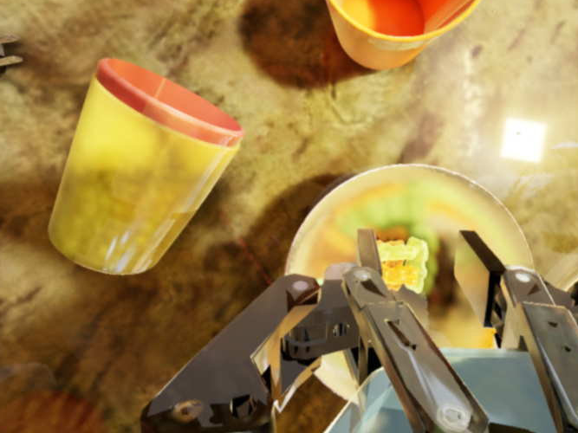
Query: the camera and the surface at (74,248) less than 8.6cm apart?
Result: No.
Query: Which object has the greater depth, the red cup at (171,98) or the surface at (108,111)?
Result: The red cup at (171,98).
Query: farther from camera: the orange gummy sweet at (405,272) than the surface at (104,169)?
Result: Yes.
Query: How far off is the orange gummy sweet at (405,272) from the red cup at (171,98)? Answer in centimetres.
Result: Around 17.0cm.
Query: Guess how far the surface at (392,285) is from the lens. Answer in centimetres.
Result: Around 23.9cm.
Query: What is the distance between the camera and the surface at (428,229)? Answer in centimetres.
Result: Around 23.6cm.
